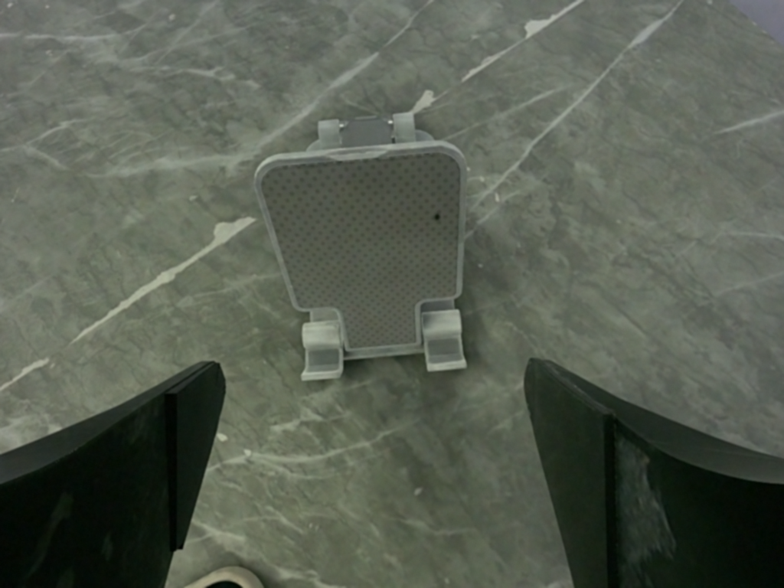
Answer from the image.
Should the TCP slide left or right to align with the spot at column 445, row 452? Right.
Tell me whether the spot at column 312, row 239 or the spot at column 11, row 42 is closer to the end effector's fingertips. The spot at column 312, row 239.
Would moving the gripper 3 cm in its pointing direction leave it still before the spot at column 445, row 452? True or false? False.
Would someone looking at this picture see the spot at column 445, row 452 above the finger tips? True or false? False.
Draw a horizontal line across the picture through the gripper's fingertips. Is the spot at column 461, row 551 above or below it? Below.
